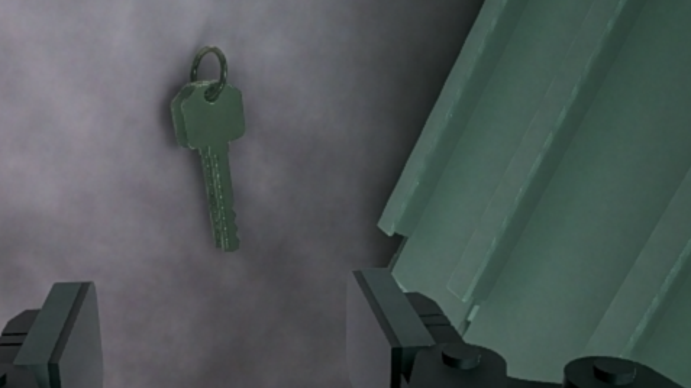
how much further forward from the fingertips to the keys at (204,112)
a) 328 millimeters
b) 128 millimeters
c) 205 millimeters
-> b)
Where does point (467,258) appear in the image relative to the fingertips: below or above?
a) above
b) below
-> a)
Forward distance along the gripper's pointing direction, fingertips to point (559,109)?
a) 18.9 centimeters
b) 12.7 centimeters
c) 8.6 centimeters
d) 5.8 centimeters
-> c)
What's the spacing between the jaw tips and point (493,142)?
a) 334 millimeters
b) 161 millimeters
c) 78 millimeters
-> b)
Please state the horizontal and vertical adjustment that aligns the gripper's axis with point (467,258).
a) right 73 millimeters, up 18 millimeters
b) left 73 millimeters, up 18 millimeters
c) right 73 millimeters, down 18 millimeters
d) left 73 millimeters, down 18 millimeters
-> c)
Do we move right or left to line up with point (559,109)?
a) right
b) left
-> a)
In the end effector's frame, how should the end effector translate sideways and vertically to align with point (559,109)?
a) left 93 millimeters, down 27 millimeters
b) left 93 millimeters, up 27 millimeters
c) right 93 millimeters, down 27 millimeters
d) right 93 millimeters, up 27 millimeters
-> d)
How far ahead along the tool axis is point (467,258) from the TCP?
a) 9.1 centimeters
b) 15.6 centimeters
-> a)
